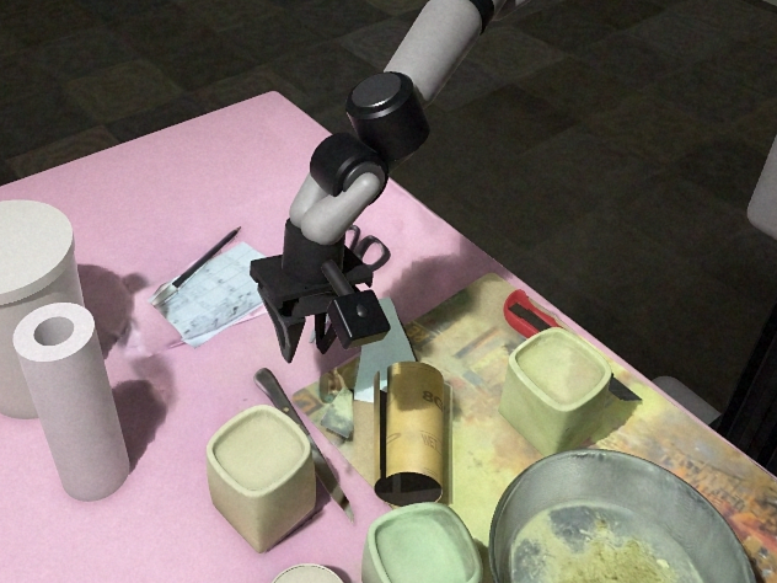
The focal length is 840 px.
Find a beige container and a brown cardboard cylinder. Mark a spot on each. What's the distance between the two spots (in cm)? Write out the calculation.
Beige container: at (274, 483), depth ≈ 74.8 cm
Brown cardboard cylinder: at (413, 449), depth ≈ 81.5 cm
Offset in the image plane ≈ 12.9 cm
Depth offset = 81.5 - 74.8 = 6.7 cm
Straight-line distance = √(offset in the image plane² + depth offset²) = √(12.9² + 6.7²) = 14.5 cm
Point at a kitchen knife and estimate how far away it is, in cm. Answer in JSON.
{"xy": [261, 375], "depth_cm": 94.9}
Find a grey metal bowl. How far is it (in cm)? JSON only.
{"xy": [537, 511], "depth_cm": 82.8}
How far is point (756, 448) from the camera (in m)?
1.29
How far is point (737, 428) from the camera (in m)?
1.31
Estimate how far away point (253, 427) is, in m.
0.81
